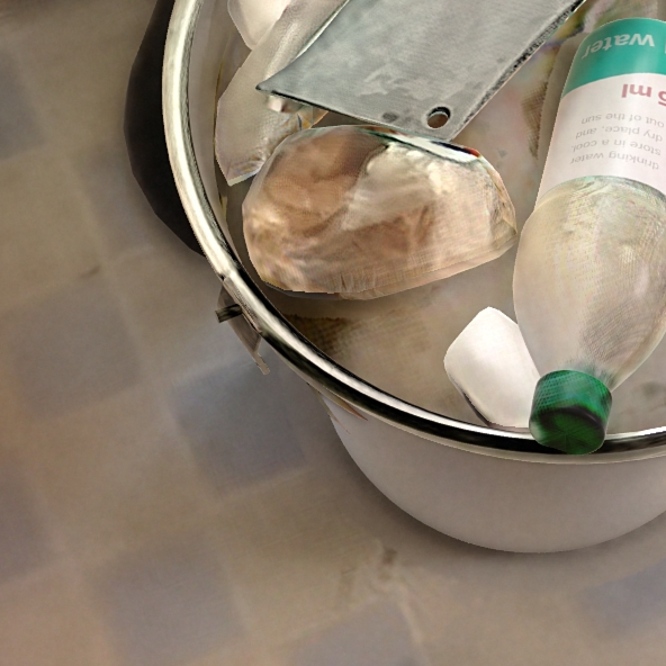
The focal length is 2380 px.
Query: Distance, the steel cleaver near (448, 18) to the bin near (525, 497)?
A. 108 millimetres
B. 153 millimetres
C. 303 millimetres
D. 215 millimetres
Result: D.
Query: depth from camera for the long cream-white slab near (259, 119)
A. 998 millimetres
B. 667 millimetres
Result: A.
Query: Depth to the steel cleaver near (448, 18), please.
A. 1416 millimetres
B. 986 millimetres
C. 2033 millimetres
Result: B.
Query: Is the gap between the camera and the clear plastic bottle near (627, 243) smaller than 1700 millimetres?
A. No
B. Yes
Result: B.
